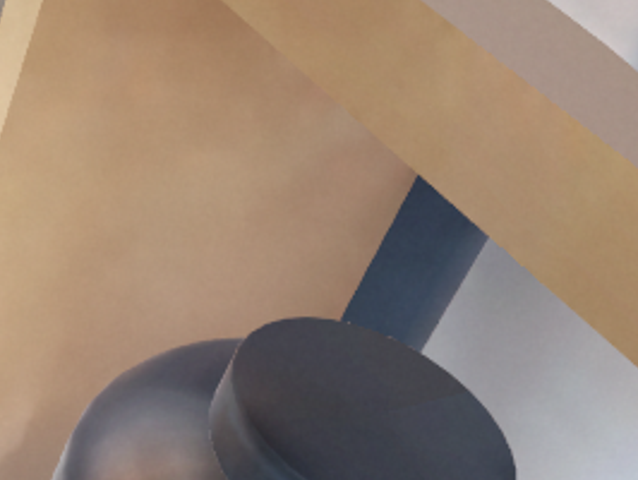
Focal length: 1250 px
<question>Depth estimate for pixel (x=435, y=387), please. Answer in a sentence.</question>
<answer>The depth at pixel (x=435, y=387) is 50.8 cm.</answer>
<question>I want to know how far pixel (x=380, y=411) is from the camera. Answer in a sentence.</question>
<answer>Along the camera's viewing axis, pixel (x=380, y=411) is 47.7 cm out.</answer>
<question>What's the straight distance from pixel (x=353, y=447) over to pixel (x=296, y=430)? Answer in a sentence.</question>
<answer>The 3D distance between pixel (x=353, y=447) and pixel (x=296, y=430) comes to 2.3 cm.</answer>
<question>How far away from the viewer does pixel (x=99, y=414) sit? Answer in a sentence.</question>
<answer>Seen from the camera, pixel (x=99, y=414) lies at a depth of 48.3 cm.</answer>
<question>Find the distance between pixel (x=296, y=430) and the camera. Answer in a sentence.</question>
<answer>Pixel (x=296, y=430) sits 44.5 cm from the camera.</answer>
